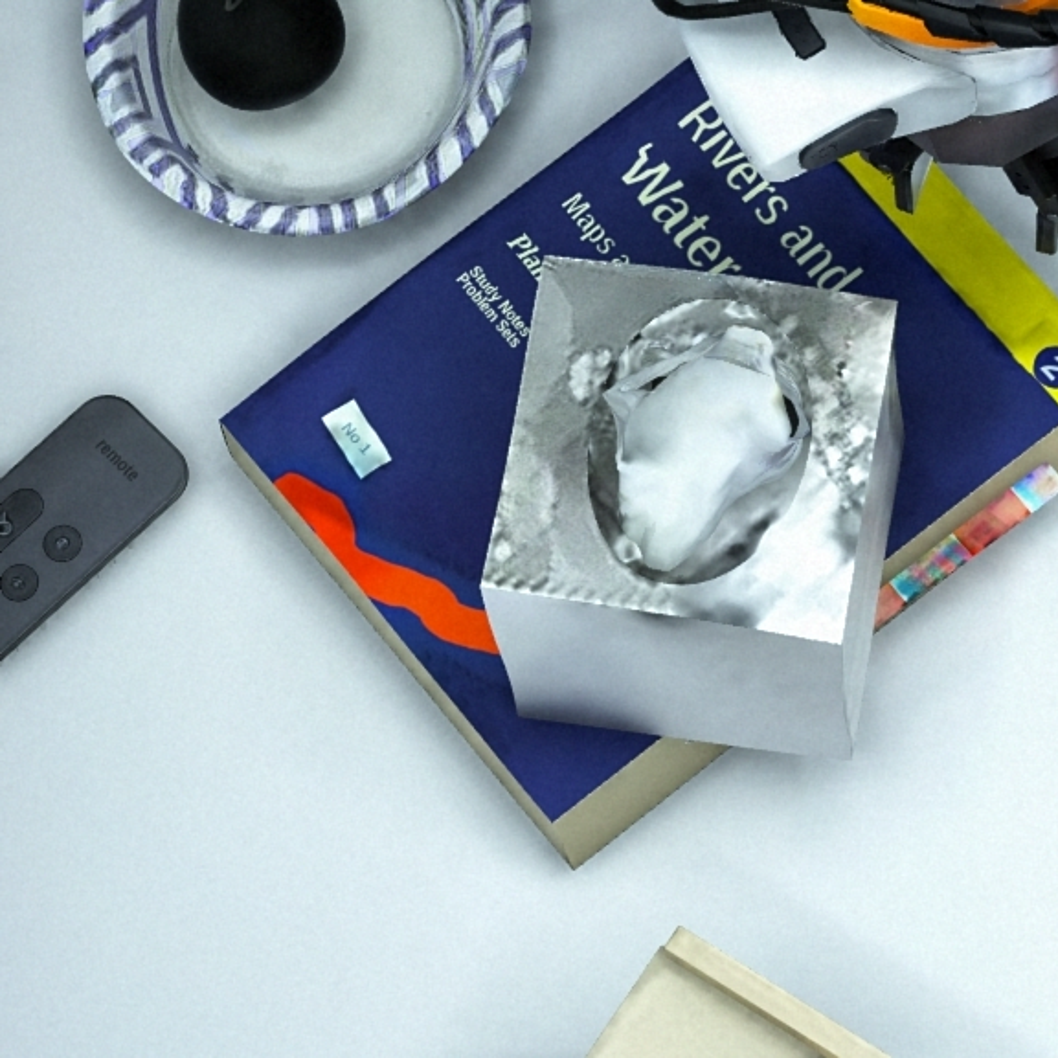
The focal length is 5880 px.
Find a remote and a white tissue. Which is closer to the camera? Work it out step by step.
Remote: pixel (109, 495), depth ≈ 197.3 cm
White tissue: pixel (684, 428), depth ≈ 175.7 cm
Comparison: 175.7 < 197.3
Closer to the camera: white tissue
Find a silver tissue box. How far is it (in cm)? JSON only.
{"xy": [641, 640], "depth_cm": 181.1}
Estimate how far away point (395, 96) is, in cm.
202.4
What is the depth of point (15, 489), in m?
1.975
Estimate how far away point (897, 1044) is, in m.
1.918
